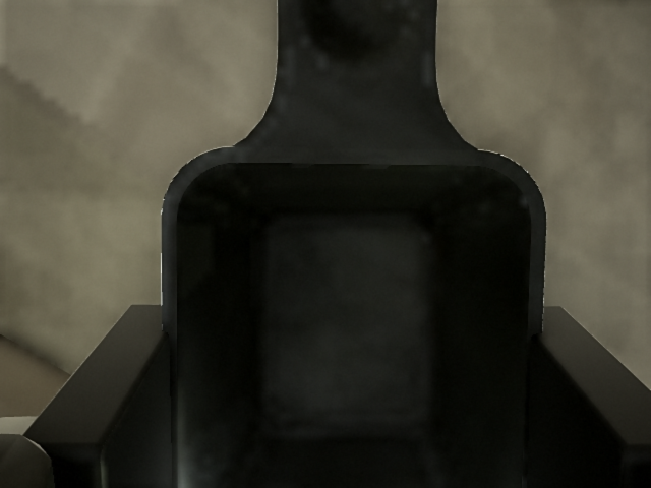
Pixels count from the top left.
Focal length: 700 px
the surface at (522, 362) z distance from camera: 0.080 metres
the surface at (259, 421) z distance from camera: 0.099 metres
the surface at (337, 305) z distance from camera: 0.099 metres
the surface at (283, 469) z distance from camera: 0.095 metres
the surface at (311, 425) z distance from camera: 0.100 metres
